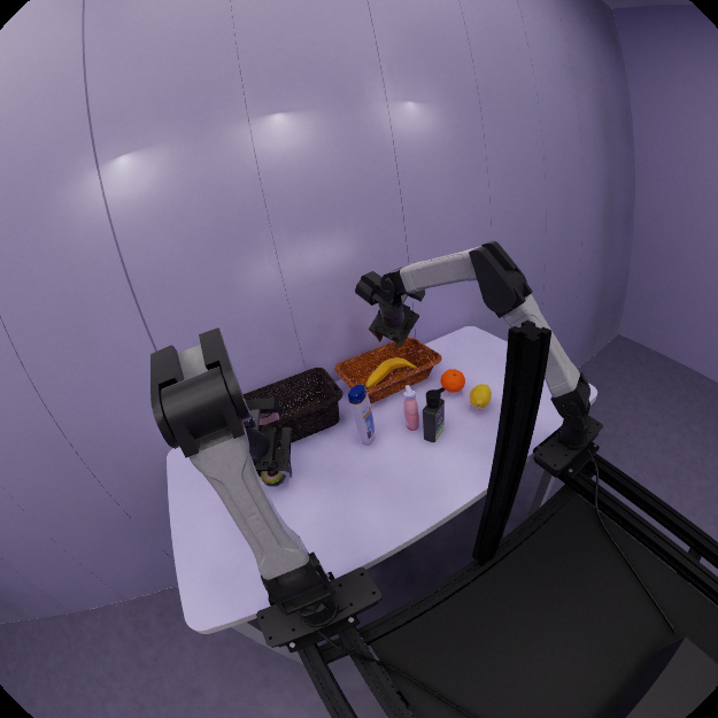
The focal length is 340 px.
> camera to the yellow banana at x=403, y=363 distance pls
~106.9 centimetres
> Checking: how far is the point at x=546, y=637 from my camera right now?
~34.0 centimetres
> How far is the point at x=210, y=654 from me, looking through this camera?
~86.5 centimetres
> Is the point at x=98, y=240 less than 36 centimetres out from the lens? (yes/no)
no
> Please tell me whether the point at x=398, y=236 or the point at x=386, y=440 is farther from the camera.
the point at x=398, y=236
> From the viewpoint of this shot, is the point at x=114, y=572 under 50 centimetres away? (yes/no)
no
